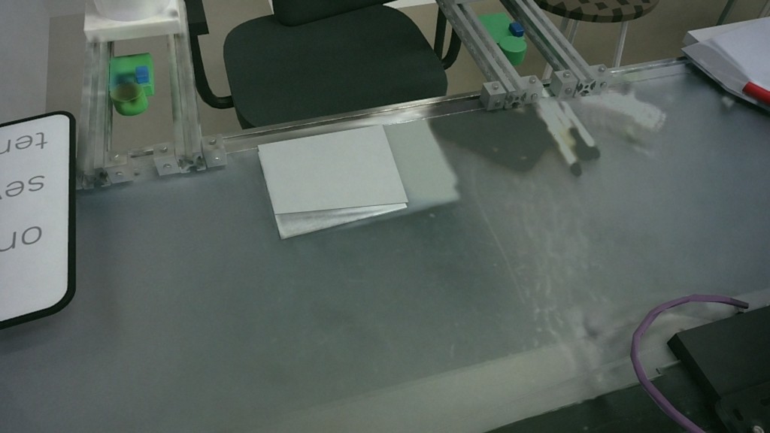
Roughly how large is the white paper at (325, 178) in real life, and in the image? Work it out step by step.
Real span ≈ 16.2 cm
Edge pixels: (269, 193), (394, 161)
Span in pixels = √((394 - 269)² + (193 - 161)²) = 129 px
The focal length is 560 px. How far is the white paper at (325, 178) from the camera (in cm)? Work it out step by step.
Distance from the camera = focal length × real span / span in pixels = 560 × 16.2 / 129 = 70.3 cm
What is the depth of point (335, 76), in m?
1.25
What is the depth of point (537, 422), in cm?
49.8
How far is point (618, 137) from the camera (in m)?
0.76
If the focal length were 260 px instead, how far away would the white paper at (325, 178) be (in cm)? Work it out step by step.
Distance from the camera = focal length × real span / span in pixels = 260 × 16.2 / 129 = 32.7 cm
